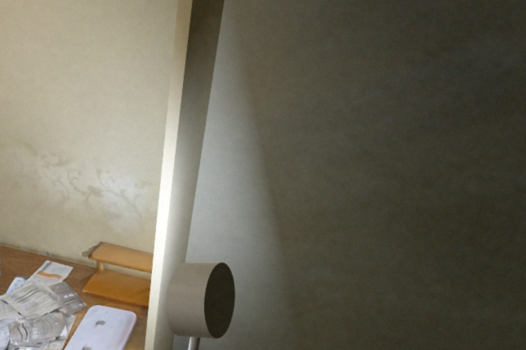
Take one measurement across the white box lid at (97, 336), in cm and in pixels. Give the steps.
True size ≈ 18.7 cm
Edge pixels: (77, 327), (123, 349)
Size in the image = √((123 - 77)² + (349 - 327)²) = 51 px
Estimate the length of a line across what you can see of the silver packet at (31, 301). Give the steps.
True size ≈ 11.9 cm
Edge pixels: (21, 314), (41, 289)
Size in the image = √((41 - 21)² + (314 - 289)²) = 32 px
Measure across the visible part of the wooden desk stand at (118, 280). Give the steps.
True size ≈ 19.8 cm
Edge pixels: (114, 299), (125, 249)
Size in the image = √((125 - 114)² + (299 - 249)²) = 51 px
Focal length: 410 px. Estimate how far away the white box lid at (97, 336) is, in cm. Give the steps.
Distance from the camera = focal length × true size / size in the image = 410 × 18.7 / 51 = 150.3 cm
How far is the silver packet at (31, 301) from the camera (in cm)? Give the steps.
Distance from the camera = focal length × true size / size in the image = 410 × 11.9 / 32 = 152.5 cm
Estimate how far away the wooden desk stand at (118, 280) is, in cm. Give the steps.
Distance from the camera = focal length × true size / size in the image = 410 × 19.8 / 51 = 159.2 cm
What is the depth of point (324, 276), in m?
1.691
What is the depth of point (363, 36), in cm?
120.8
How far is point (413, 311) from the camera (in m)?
1.754
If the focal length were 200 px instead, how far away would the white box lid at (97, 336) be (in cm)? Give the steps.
Distance from the camera = focal length × true size / size in the image = 200 × 18.7 / 51 = 73.3 cm
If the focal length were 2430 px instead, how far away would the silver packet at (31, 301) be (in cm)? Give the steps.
Distance from the camera = focal length × true size / size in the image = 2430 × 11.9 / 32 = 903.7 cm
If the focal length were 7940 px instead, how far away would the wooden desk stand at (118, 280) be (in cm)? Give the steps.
Distance from the camera = focal length × true size / size in the image = 7940 × 19.8 / 51 = 3082.6 cm
